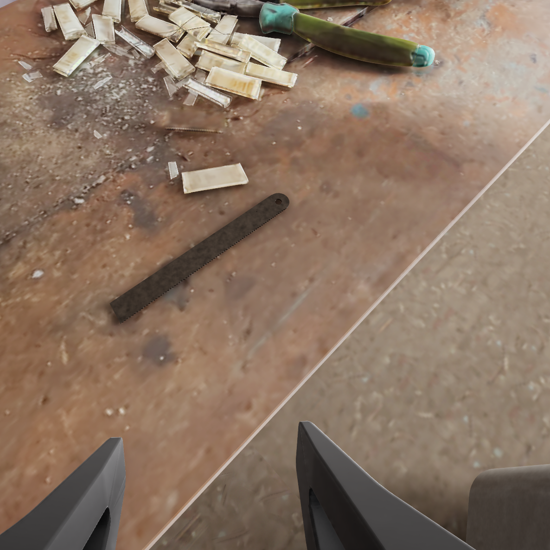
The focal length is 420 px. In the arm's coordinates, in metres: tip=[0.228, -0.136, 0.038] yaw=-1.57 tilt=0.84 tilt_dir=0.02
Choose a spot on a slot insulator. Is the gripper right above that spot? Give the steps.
Slot insulator: pixel (66, 12)
Where the gripper would land: (218, 466)
Gap right in the picture ≈ -0.114 m
Gap up in the picture ≈ 0.308 m
Picture right, in the arm's axes = (cos(yaw), sin(yaw)) = (cos(-1.57), sin(-1.57)) = (0.001, -1.000)
Picture up, in the arm's axes = (-sin(yaw), cos(yaw)) = (1.000, 0.001)
Move = gap right * picture right + gap up * picture up = -0.114 * (0.001, -1.000) + 0.308 * (1.000, 0.001) = (0.308, 0.114) m
Target = tip + move = (0.228, -0.136) + (0.308, 0.114) = (0.536, -0.022) m
Distance to move = sqrt(0.308^2 + 0.114^2) = 0.328 m
Lined up (within 0.02 m)? 0.328 >= 0.02, so no
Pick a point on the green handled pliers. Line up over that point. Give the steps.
Green handled pliers: pixel (364, 48)
Where the gripper would land: (218, 466)
Gap right in the picture ≈ 0.102 m
Gap up in the picture ≈ 0.258 m
Picture right, in the arm's axes = (cos(yaw), sin(yaw)) = (cos(-1.57), sin(-1.57)) = (0.001, -1.000)
Picture up, in the arm's axes = (-sin(yaw), cos(yaw)) = (1.000, 0.001)
Move = gap right * picture right + gap up * picture up = 0.102 * (0.001, -1.000) + 0.258 * (1.000, 0.001) = (0.258, -0.102) m
Target = tip + move = (0.228, -0.136) + (0.258, -0.102) = (0.486, -0.238) m
Distance to move = sqrt(0.258^2 + (-0.102)^2) = 0.277 m
Lined up to begin with (within 0.02 m)? 0.277 >= 0.02, so no
